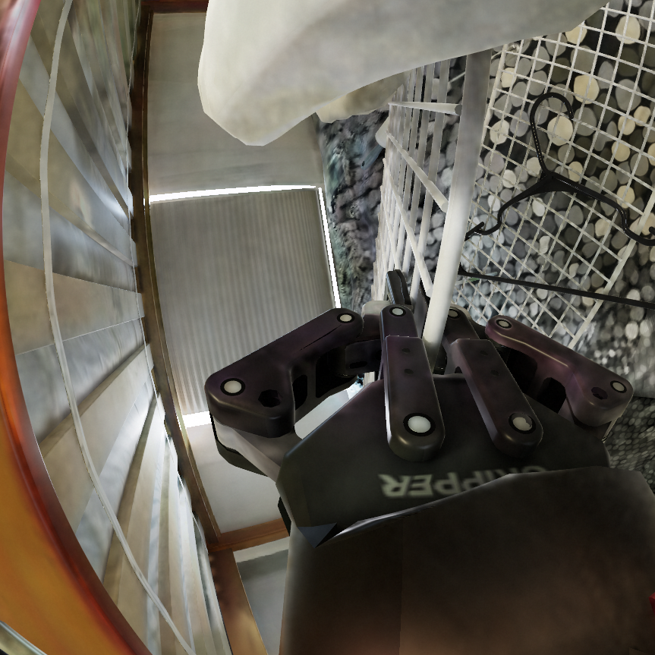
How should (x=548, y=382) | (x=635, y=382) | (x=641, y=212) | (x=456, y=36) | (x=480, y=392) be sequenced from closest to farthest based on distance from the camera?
(x=456, y=36) < (x=480, y=392) < (x=548, y=382) < (x=641, y=212) < (x=635, y=382)

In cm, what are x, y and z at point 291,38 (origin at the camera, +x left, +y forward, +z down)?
(0.5, 3.8, -3.8)

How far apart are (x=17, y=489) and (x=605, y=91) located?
68.5 centimetres

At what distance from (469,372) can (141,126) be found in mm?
1242

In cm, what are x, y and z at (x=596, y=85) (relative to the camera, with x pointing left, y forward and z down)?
(-38.8, 33.0, -32.6)

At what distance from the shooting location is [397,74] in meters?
0.157

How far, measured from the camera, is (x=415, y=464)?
73 mm

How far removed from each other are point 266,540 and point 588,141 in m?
1.423

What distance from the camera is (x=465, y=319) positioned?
12.1 centimetres

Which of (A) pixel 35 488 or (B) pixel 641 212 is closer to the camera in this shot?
(A) pixel 35 488

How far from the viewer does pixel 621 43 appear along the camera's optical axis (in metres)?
0.186

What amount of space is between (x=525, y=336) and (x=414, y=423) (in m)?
0.064

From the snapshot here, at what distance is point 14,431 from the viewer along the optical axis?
0.392 feet

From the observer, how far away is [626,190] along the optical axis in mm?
249

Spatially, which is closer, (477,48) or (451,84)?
(477,48)

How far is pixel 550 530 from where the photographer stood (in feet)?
0.108

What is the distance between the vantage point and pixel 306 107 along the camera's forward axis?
71 mm

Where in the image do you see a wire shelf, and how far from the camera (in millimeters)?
[443,274], 100 millimeters
